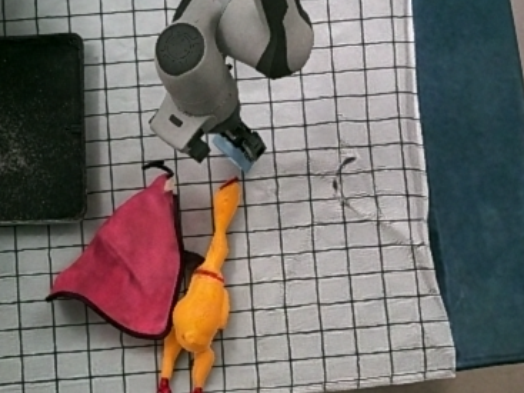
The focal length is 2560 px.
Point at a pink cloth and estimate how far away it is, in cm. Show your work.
Location: (146, 277)
Edge pixels: (105, 319), (174, 180)
Size in pixels = √((174 − 105)² + (319 − 180)²) = 155 px
Physical size ≈ 22.1 cm
Distance from the camera = focal length × physical size ÷ size in pixels = 2560 × 22.1 ÷ 155 = 365.0 cm
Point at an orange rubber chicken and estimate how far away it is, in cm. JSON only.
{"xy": [199, 315], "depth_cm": 361.0}
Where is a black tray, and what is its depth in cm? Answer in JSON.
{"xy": [29, 122], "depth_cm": 373.2}
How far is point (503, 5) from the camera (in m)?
3.783
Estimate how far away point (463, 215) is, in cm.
371.5
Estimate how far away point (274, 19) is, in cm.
335.1
